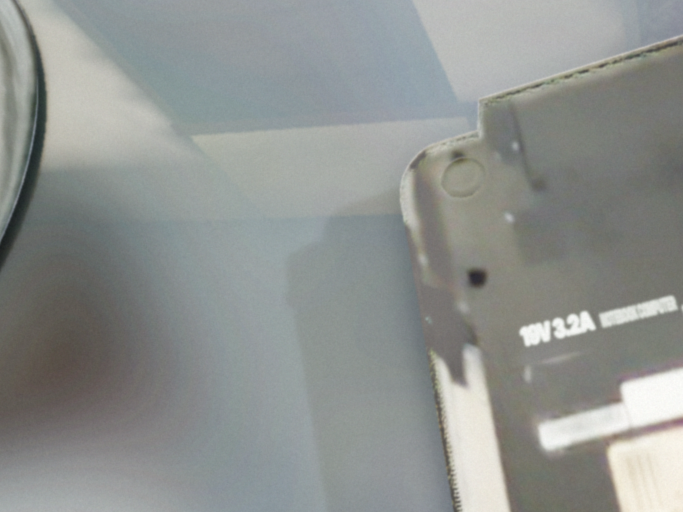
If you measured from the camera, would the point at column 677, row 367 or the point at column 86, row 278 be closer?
the point at column 677, row 367
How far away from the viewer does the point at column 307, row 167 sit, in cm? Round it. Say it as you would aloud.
thirty-eight centimetres
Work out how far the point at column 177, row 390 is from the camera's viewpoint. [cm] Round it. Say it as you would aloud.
thirty-six centimetres
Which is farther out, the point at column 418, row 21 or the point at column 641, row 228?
the point at column 418, row 21
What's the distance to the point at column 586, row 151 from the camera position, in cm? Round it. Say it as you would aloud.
twenty-nine centimetres
